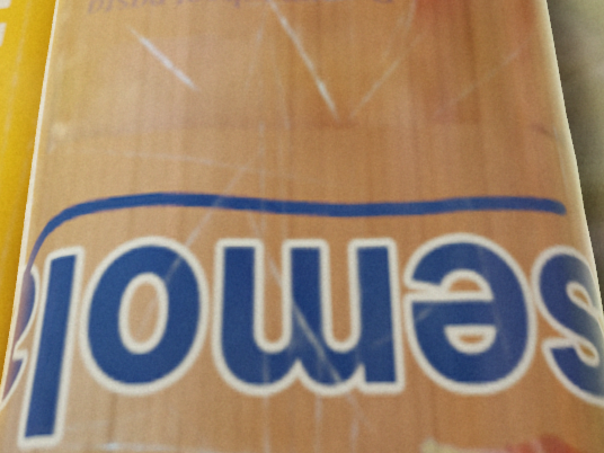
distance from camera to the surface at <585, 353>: 97 millimetres
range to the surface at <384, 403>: 91 millimetres
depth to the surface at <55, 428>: 91 millimetres
